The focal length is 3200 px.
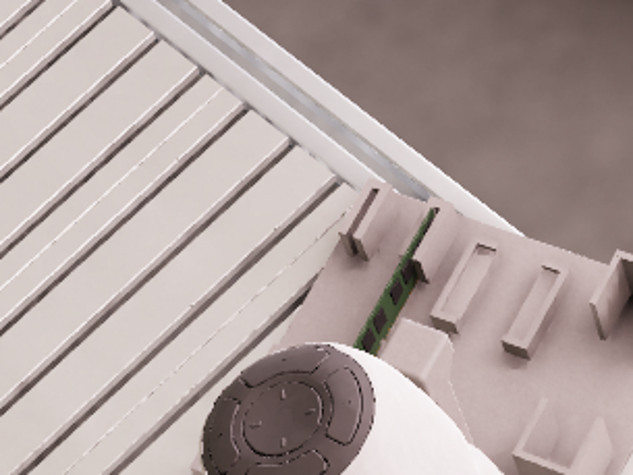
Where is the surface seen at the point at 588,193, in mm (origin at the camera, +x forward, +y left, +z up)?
(2755, -234, 37)

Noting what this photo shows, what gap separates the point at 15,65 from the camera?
191.7cm

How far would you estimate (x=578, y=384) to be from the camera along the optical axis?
5.636 ft

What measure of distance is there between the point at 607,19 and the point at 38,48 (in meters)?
1.020

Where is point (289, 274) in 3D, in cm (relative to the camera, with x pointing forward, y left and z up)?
(179.8, 1.5, -2.1)

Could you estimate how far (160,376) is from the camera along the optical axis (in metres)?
1.782

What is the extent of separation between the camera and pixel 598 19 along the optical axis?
9.338 ft

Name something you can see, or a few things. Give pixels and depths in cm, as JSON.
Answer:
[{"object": "green memory module", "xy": [401, 274], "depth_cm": 175.0}]

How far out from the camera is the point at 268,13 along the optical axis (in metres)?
2.930

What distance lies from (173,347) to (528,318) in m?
0.203

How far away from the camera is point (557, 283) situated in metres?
1.738

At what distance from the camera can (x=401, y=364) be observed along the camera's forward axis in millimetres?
1582

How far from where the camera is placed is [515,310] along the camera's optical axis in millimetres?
1750

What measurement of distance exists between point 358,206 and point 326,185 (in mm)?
54

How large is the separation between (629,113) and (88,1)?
3.120 ft
